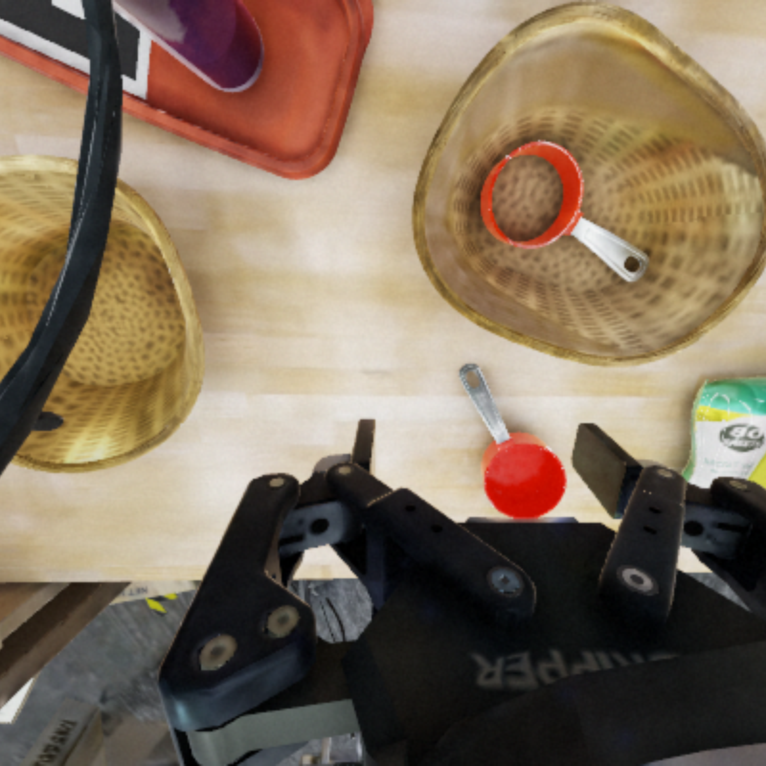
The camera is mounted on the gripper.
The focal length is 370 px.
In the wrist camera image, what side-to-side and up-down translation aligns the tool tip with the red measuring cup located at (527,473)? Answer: 89 millimetres right and 126 millimetres down, then it's aligned.
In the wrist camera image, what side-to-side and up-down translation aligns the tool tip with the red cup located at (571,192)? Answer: 84 millimetres right and 116 millimetres up, then it's aligned.
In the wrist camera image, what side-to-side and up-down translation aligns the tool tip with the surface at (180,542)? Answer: 269 millimetres left and 211 millimetres down, then it's aligned.
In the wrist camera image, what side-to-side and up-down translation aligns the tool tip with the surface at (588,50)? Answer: 68 millimetres right and 177 millimetres up, then it's aligned.
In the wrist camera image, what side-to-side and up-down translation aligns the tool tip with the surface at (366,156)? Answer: 56 millimetres left and 142 millimetres up, then it's aligned.
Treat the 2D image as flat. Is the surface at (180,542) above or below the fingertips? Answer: The surface at (180,542) appears below the fingertips in the 2D image.
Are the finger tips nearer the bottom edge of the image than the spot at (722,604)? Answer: No.
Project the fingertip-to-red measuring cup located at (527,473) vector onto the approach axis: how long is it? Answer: 151 millimetres from the fingertips.
